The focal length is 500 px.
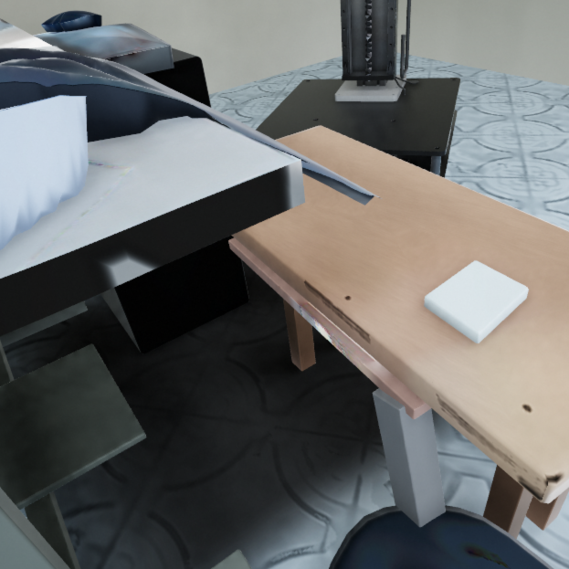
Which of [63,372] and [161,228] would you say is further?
[63,372]

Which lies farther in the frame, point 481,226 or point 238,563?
point 238,563

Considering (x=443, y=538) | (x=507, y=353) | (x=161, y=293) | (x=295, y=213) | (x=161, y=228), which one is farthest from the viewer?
(x=161, y=293)

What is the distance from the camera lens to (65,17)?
910mm

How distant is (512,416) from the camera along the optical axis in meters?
0.395

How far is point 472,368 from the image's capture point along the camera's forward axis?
0.440 m

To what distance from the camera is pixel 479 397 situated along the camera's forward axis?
0.414 meters

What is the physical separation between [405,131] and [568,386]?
866 mm

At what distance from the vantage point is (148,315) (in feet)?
3.859

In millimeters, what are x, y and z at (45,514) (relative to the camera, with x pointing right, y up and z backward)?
(-373, -360, -781)

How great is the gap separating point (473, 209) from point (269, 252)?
274 mm

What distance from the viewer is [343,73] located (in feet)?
4.500

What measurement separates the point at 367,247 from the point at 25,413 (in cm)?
72.5

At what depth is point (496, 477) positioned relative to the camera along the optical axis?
0.636 metres

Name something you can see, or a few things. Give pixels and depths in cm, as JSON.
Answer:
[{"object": "white box", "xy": [480, 305], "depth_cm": 48.5}]

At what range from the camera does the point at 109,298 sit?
4.221 feet

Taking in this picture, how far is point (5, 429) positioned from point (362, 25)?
1.238 meters

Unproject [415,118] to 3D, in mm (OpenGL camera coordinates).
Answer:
(317, 402, -1222)
